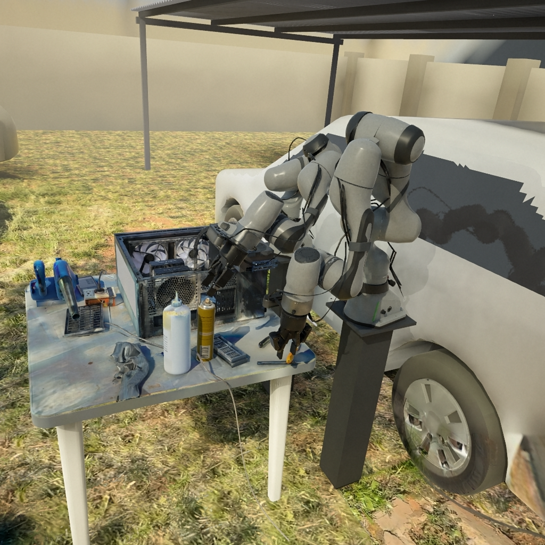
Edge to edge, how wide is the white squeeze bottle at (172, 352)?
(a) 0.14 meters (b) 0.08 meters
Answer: (b) 0.08 meters
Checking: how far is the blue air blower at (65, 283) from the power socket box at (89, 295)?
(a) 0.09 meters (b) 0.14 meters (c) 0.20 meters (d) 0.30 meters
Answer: (b) 0.14 meters
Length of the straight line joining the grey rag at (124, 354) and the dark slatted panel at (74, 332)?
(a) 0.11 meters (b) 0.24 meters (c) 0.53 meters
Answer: (b) 0.24 meters
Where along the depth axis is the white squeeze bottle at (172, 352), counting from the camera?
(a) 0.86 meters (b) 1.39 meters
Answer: (b) 1.39 meters
